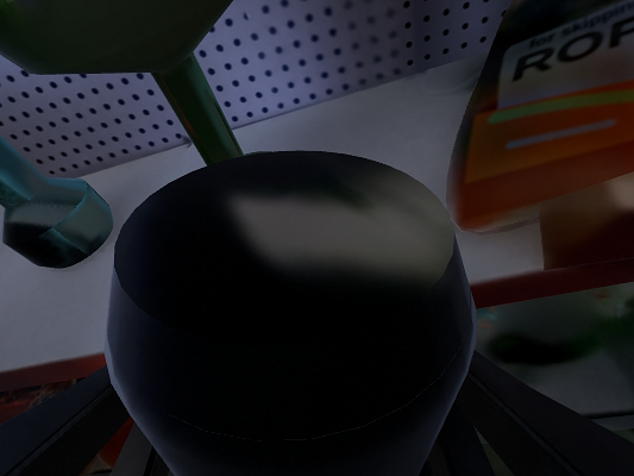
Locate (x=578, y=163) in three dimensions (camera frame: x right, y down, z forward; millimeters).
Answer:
(142, -40, 191)

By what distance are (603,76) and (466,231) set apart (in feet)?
0.424

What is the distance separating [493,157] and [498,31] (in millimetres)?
143

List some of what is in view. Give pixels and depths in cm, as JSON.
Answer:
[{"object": "dark cylinder", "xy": [356, 453], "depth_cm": 4.1}, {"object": "teal dumbbell", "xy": [73, 219], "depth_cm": 25.1}]

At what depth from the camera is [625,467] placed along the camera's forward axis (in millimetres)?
45

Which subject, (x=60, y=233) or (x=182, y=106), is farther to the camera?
(x=60, y=233)

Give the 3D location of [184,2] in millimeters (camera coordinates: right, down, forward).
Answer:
(-52, -92, 129)

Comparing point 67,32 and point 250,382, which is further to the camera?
point 67,32

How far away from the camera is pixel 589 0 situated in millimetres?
247

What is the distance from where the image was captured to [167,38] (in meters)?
0.141

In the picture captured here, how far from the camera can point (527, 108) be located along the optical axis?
0.699ft

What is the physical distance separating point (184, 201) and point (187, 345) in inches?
1.28

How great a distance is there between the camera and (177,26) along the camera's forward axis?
0.136 meters

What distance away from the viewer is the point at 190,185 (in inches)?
2.67

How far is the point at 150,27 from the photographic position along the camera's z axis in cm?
12.8

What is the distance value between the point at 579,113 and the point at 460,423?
0.204 metres

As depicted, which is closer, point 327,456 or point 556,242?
point 327,456

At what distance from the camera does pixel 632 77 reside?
0.206m
